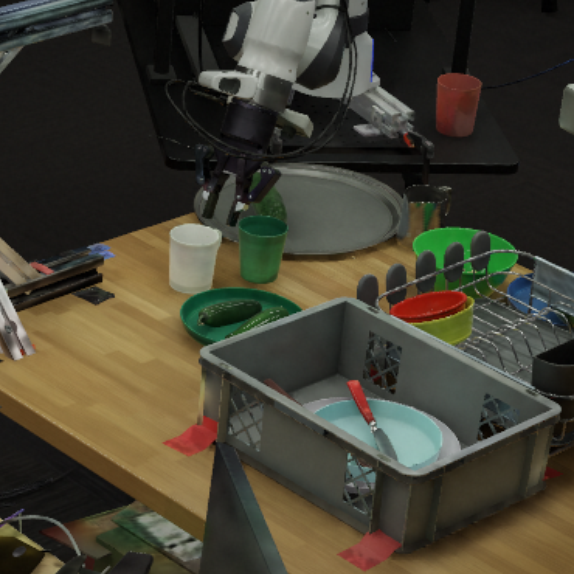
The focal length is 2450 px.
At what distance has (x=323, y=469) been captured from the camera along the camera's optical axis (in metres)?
3.099

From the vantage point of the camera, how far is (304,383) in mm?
3381

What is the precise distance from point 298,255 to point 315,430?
2.377 feet

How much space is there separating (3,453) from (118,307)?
115.2 cm

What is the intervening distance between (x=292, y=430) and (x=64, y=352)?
449mm

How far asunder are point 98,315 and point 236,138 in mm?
330

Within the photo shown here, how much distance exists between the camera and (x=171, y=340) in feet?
11.435

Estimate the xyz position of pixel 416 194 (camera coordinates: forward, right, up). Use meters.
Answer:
(3.848, 0.203, 0.145)

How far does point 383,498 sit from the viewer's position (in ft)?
9.939

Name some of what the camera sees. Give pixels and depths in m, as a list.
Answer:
- red tape [374, 543]: 3.036 m
- grey storage bin [498, 478]: 3.123 m
- red cup [461, 98]: 4.201 m
- white mug [199, 248]: 3.583 m
- green cup [269, 241]: 3.631 m

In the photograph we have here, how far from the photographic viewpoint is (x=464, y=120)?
166.30 inches

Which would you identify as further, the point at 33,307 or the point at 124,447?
the point at 33,307

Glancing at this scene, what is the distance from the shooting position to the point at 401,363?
3329mm

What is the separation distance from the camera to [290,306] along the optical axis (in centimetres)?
357.6

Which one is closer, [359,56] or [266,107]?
[266,107]

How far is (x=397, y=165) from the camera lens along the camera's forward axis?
4.118 meters

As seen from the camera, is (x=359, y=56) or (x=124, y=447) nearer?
(x=124, y=447)

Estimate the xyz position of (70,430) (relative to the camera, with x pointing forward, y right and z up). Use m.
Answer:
(3.233, -0.286, -0.190)
